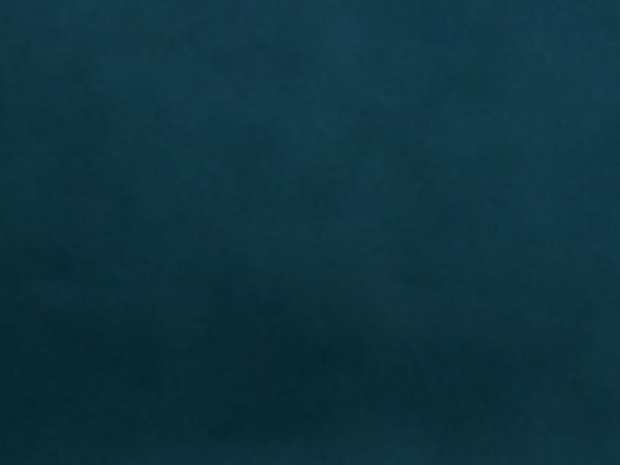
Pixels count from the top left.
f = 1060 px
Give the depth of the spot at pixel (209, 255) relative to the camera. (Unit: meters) 0.156 m
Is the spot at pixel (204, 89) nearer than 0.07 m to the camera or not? No
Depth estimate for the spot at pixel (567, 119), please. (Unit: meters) 0.150 m
